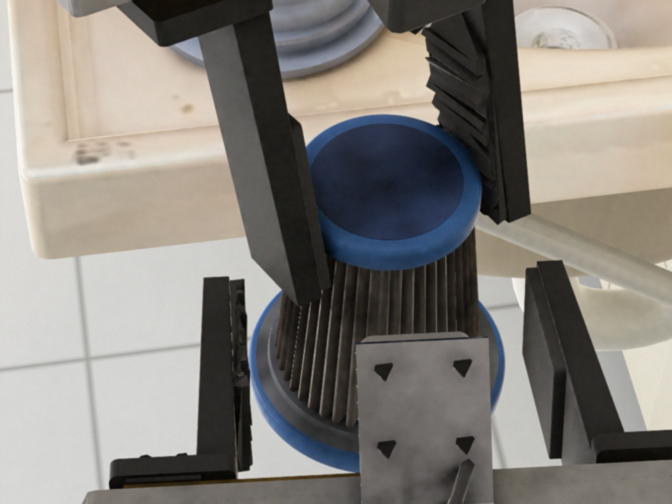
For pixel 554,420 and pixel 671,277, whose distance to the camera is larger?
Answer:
pixel 671,277
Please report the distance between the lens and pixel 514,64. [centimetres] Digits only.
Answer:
47.1
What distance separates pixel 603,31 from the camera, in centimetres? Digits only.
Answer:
113.2
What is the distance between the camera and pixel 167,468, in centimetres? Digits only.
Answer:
42.5
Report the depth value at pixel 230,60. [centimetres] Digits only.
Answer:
44.6
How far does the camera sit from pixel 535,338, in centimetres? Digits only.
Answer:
49.0
